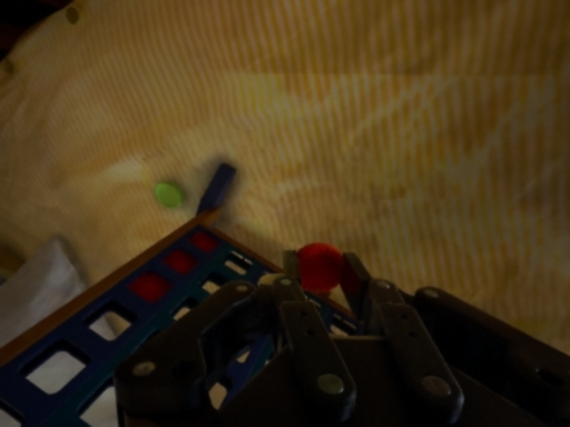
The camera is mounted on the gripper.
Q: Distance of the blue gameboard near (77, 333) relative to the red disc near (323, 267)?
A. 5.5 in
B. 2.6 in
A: A. 5.5 in
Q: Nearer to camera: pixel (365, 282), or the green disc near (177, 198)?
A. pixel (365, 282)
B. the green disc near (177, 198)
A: A. pixel (365, 282)
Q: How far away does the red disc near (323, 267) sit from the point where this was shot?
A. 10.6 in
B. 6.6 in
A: B. 6.6 in
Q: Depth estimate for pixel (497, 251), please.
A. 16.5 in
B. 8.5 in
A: B. 8.5 in
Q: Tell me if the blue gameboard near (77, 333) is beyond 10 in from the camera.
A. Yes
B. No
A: B. No
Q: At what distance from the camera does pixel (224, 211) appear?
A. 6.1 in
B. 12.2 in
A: B. 12.2 in
